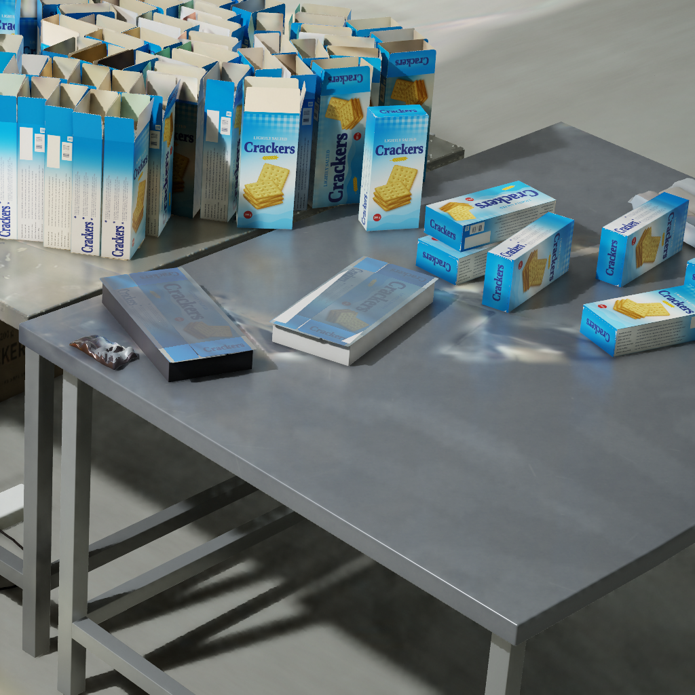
Depth estimate for the open cracker box near (273, 195), please. Roughly is fine.
Answer: Around 4.8 m.
camera to the sealed cracker box near (453, 224) distance pls
Roughly is fine.
Answer: Around 4.6 m.
So how far is the open cracker box near (273, 195) from the point at (486, 365)? Roughly is fine.
Answer: Around 0.7 m.
7 m — is the flat cracker box near (170, 312) closer than that to the camera?
Answer: Yes.
I'd like to know which is nearer the camera: the point at (684, 575) or the point at (208, 331).
Answer: The point at (208, 331).
